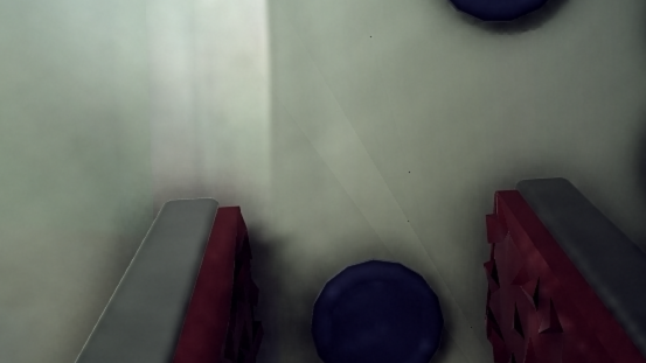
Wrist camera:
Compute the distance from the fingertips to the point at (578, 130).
Distance is 29 mm.
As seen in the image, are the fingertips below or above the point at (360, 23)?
The fingertips appear below the point at (360, 23) in the image.
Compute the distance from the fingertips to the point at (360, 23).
Distance is 27 mm.
